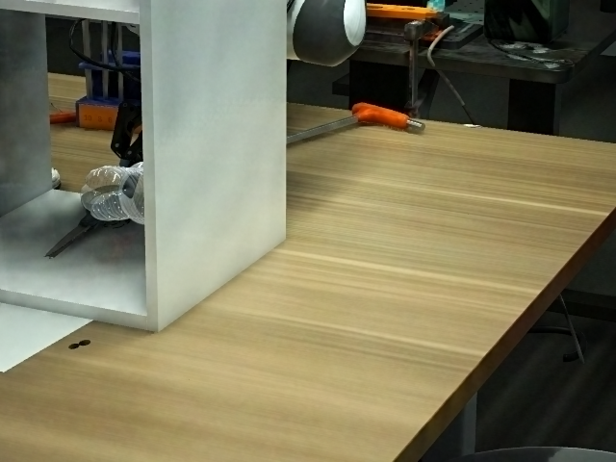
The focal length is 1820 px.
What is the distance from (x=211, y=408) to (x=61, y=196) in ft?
1.861

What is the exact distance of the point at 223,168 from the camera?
1.835 meters

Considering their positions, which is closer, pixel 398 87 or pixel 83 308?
pixel 83 308

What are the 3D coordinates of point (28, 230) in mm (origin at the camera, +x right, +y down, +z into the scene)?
(-305, -1, 1981)

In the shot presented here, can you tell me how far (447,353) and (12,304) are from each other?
44.0 cm

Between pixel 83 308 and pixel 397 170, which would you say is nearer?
pixel 83 308

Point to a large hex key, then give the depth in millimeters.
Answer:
(396, 117), 2410 millimeters

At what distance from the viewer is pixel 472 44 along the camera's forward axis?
2.540 meters

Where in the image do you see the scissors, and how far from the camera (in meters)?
(84, 225), 1.974 meters

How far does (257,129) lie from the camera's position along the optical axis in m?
1.896

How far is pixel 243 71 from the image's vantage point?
6.057 ft

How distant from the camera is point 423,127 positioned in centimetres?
239.1

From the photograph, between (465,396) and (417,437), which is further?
(465,396)

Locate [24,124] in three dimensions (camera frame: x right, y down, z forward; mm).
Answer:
(-318, -119, 2040)

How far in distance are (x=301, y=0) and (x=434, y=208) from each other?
28.9 cm

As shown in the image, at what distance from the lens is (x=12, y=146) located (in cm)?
202.4

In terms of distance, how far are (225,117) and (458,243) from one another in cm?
33.1

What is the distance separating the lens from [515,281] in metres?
1.892

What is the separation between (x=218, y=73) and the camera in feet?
5.881
